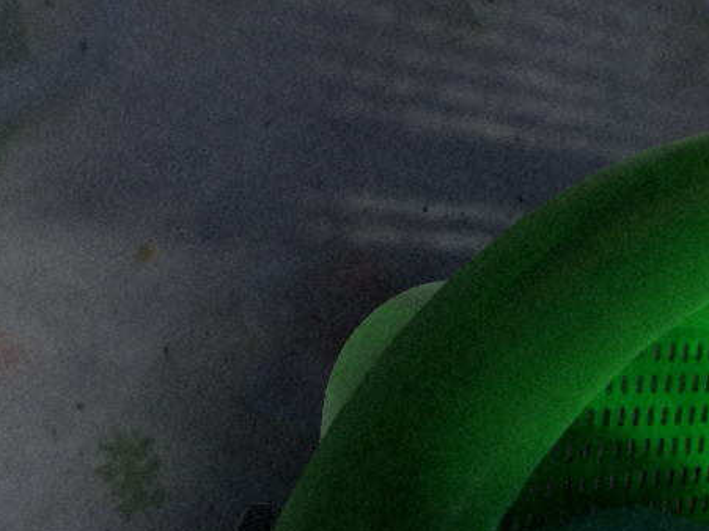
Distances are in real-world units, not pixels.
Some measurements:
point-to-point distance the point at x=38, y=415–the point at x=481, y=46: 9 in
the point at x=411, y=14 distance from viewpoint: 8 in
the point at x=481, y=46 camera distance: 9 in
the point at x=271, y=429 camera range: 8 in
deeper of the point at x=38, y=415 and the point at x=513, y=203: the point at x=513, y=203
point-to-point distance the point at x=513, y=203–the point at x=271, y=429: 6 in
